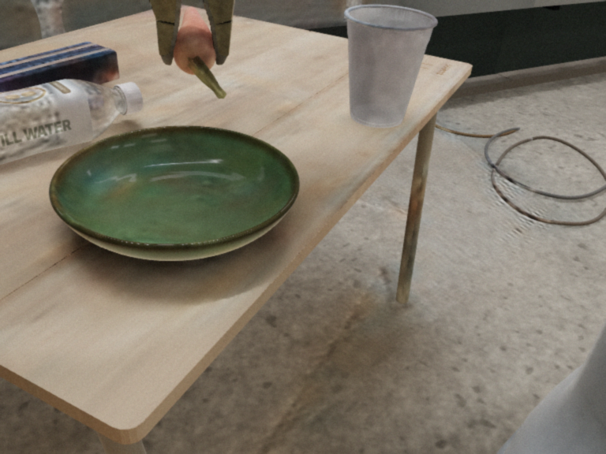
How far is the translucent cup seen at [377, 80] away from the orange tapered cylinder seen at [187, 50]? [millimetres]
roughly 215 mm

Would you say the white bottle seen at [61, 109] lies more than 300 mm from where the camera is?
yes

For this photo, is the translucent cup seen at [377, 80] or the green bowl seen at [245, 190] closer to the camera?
the green bowl

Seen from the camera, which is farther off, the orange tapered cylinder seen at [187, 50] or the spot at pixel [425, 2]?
the spot at pixel [425, 2]

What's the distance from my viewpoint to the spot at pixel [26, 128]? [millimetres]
roughly 545 mm

